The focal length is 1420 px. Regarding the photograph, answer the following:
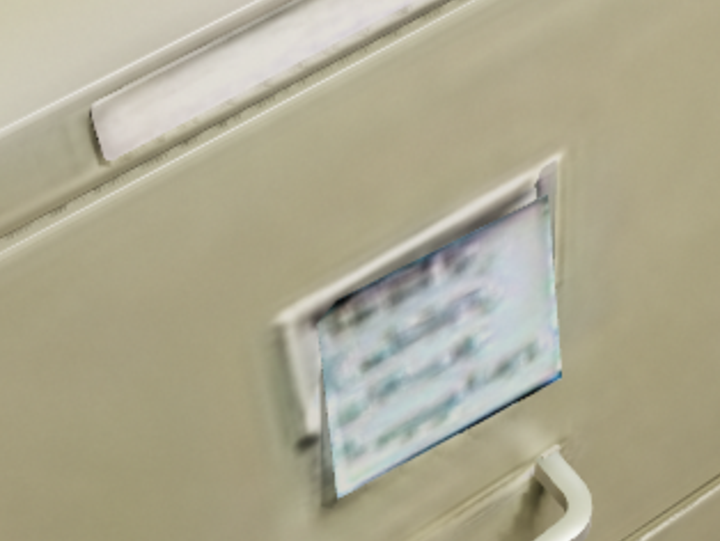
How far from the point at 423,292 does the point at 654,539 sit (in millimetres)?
259

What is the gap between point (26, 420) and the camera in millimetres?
318

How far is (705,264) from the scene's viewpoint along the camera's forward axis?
0.467 metres

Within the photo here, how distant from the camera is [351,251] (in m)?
0.351

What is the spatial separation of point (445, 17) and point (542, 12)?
30 mm

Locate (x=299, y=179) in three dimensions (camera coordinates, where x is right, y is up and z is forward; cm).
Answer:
(-1.4, 2.0, 32.2)

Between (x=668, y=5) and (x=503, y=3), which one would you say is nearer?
(x=503, y=3)

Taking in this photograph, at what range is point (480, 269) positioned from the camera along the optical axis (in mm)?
385

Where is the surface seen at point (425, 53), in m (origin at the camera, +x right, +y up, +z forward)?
(0.015, 0.049, 0.321)

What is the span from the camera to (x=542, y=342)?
1.383ft

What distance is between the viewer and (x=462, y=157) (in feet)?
1.161

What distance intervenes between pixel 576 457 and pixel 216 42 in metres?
0.263

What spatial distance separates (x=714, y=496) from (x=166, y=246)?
1.174 ft

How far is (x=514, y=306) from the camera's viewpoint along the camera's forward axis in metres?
0.403

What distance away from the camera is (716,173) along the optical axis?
1.425ft

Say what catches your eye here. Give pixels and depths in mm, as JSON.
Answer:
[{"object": "paper note", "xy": [402, 342], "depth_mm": 385}]

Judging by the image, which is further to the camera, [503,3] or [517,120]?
[517,120]
